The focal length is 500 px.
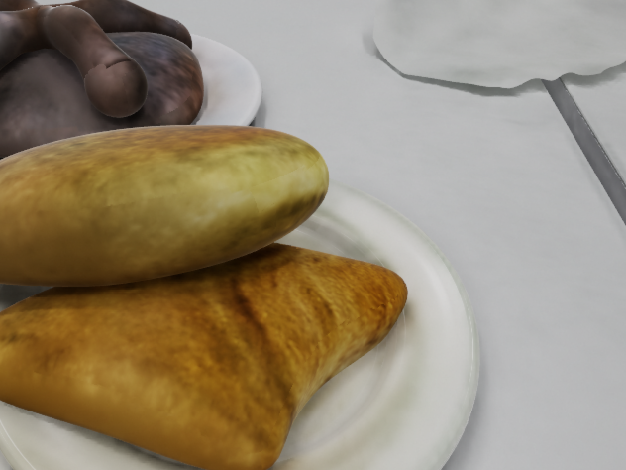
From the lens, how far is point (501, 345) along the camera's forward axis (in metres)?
0.16

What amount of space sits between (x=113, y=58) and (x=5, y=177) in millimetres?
100

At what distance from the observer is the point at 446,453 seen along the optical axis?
0.11 metres

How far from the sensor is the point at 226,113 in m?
0.24

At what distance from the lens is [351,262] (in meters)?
0.15

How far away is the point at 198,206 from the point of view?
0.11 m

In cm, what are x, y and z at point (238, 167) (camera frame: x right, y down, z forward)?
(-1.8, -1.5, 11.6)

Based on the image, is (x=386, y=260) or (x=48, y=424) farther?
(x=386, y=260)

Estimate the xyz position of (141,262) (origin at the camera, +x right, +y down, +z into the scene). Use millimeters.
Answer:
(-41, 7, 114)

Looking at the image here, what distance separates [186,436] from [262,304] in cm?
3.8

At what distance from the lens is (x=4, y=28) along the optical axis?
20.6 cm

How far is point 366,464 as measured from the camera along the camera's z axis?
0.11m

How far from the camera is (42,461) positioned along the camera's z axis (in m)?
0.10

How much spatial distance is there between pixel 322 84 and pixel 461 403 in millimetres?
212

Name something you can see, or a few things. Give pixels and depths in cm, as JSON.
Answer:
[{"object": "white napkin", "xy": [411, 33], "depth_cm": 33.3}, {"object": "golden bread roll", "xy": [139, 216], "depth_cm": 10.7}]

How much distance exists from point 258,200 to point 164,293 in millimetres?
33

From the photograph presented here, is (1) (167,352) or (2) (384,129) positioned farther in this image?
(2) (384,129)
